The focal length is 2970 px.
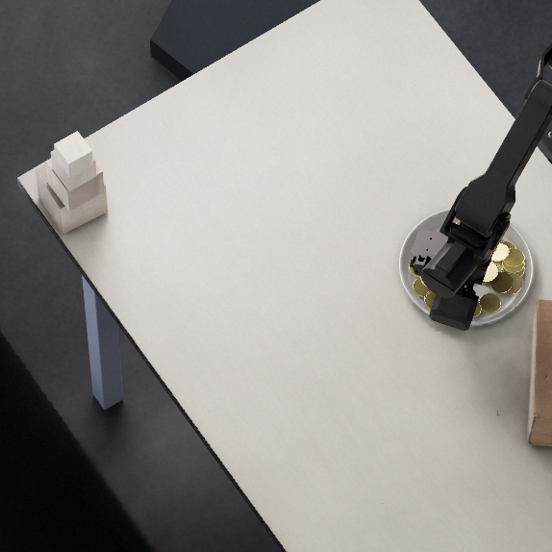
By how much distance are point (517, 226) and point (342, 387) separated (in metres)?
0.383

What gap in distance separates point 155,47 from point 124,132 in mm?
926

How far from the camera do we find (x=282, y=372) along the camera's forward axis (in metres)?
4.387

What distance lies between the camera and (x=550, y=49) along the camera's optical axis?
4180 mm

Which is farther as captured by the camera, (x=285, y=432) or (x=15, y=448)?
(x=15, y=448)

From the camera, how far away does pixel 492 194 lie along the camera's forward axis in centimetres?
417.2

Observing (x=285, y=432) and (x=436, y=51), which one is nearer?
(x=285, y=432)

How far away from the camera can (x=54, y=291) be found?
17.361 feet

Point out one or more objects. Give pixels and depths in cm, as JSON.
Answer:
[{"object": "light grey plate", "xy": [514, 303], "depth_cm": 443.5}, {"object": "cube", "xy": [92, 188], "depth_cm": 440.2}]

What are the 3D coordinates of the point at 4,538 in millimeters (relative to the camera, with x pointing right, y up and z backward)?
(-464, -448, -5067)

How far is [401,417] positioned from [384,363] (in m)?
0.091

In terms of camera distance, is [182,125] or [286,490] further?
[182,125]

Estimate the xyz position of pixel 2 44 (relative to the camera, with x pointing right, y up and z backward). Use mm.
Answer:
(-510, 431, -5535)

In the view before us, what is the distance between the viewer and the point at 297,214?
4.513 m

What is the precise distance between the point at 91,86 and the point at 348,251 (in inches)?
45.29

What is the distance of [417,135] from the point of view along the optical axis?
4582 millimetres

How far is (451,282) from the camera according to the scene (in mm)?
4197

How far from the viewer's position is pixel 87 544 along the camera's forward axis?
5063 millimetres
